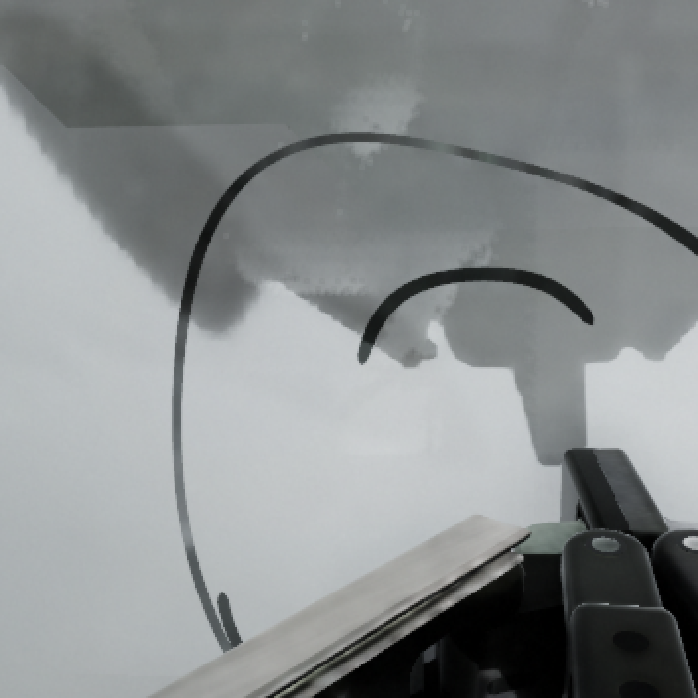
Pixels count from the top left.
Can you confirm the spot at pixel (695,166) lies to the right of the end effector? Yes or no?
yes
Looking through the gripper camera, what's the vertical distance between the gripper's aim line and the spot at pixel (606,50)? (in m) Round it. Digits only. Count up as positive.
0.08
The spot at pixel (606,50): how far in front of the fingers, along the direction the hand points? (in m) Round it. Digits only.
0.06
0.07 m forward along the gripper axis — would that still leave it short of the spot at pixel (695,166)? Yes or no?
no
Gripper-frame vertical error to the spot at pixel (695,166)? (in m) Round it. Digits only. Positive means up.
0.06
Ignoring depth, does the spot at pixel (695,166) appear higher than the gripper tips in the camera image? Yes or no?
yes
